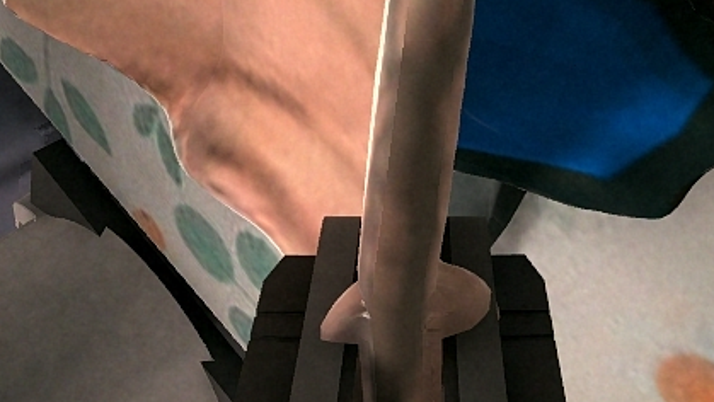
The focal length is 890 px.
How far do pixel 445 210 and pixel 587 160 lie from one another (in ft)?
0.26

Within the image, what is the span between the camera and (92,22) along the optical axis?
0.667 ft

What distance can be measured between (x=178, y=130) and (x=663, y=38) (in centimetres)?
10.2

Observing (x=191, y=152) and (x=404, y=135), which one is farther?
(x=191, y=152)

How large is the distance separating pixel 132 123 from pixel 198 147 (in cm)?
16.9

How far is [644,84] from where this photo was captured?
14.8 cm

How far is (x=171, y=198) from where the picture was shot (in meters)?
0.35

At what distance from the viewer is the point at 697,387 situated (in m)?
0.20

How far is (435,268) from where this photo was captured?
0.10m

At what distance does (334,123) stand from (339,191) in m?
0.01

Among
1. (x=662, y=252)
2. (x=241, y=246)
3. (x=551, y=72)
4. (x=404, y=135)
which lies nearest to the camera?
(x=404, y=135)

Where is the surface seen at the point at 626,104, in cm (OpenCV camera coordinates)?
(4.7, -1.7, 15.3)

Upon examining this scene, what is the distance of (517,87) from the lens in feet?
0.53

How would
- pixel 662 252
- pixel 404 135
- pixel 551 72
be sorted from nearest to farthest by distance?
pixel 404 135
pixel 551 72
pixel 662 252

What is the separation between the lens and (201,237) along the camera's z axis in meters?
0.35

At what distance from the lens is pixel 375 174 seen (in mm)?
92

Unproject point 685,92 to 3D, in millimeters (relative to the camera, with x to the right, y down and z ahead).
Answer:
(56, -18, 147)

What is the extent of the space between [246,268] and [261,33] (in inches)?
6.91

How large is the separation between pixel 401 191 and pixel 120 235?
328 millimetres

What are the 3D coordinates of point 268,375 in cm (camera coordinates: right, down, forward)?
(-1.0, 2.0, 10.4)

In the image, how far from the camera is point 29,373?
1.187 feet

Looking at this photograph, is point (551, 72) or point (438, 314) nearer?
point (438, 314)
